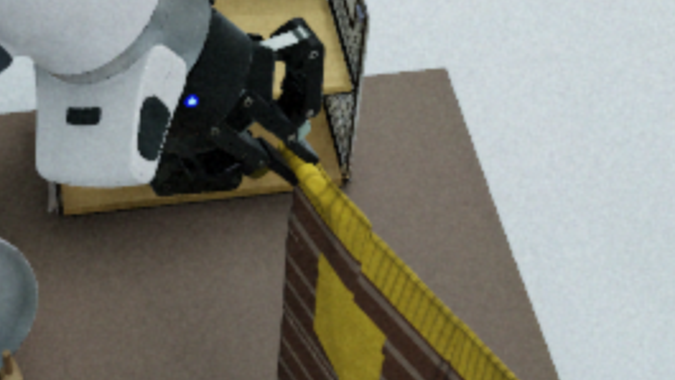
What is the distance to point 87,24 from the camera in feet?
2.414

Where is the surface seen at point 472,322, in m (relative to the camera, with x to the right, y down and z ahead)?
(0.131, 0.129, 1.552)

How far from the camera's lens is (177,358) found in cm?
150.0

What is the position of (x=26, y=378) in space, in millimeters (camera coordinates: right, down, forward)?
(-294, 178, 1473)

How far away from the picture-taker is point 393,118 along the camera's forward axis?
1.722 metres

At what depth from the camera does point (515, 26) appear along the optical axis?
1.831 m

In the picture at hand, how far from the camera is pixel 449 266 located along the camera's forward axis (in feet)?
5.232

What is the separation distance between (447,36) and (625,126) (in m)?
0.228

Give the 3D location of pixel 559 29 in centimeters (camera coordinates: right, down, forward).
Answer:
(25.7, -18.7, 183.3)

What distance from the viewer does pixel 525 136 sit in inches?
67.70

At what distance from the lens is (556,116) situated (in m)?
1.742

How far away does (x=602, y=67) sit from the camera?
70.72 inches

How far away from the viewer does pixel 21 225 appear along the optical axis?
1590 mm
